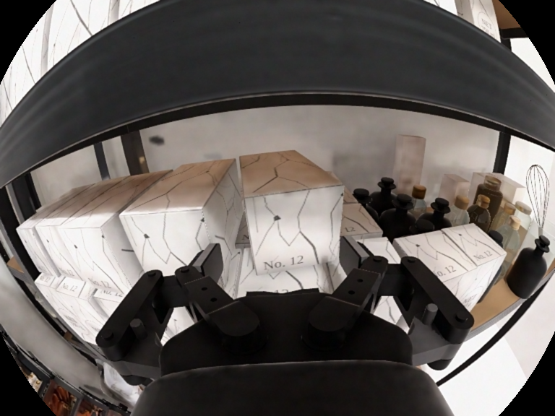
Prompt: Work out how far left or right the white box at <298, 216> is from the claw. (in cm)
Response: Something like 1.4 cm right.

Prompt: For the gripper to line up with the white box at <298, 216>, what vertical move in the gripper frame is needed? (in cm)
Response: 2.2 cm up in the wrist view.

Prompt: For this frame, decide whether the end effector is aligned with the point at <307, 171> to within 3 cm. True or false?
Response: false

Prompt: Which direction, left or right, aligns the end effector with the point at <240, 279>?
Response: I'm going with left.

